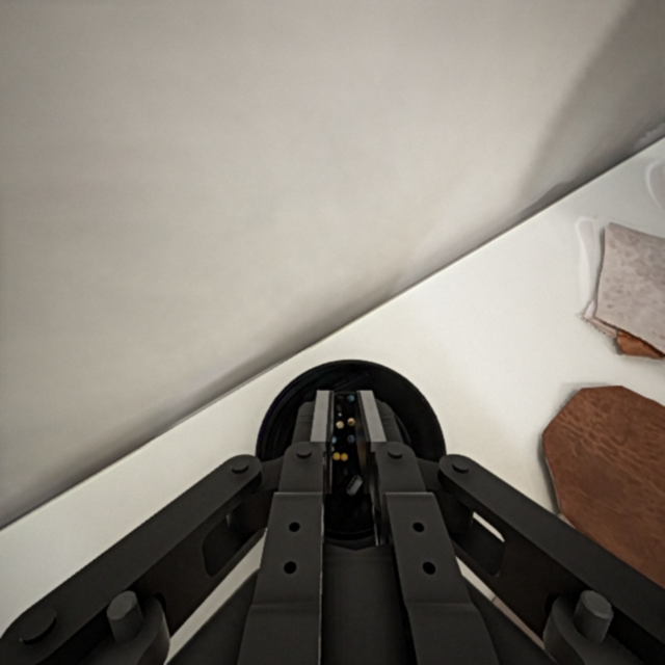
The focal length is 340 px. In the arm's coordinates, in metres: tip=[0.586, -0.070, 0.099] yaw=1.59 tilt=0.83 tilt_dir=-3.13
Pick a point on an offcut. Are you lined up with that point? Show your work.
Offcut: at (590, 309)
Going straight down, the gripper lands at: (342, 432)
Gap right in the image ≈ 0.193 m
Gap up in the image ≈ 0.101 m
Image right, in the arm's axes = (cos(yaw), sin(yaw)) = (cos(1.59), sin(1.59)) = (-0.019, 1.000)
Image up, in the arm's axes = (-sin(yaw), cos(yaw)) = (-1.000, -0.019)
Move = gap right × image right + gap up × image up = 0.193 × (-0.019, 1.000) + 0.101 × (-1.000, -0.019) = (-0.105, 0.191) m
New position = tip + move = (0.586, -0.070) + (-0.105, 0.191) = (0.481, 0.121) m
Length of the move = √((-0.105)² + 0.191²) = 0.218 m
Lined up (within 0.02 m)? 0.218 ≥ 0.02, so no
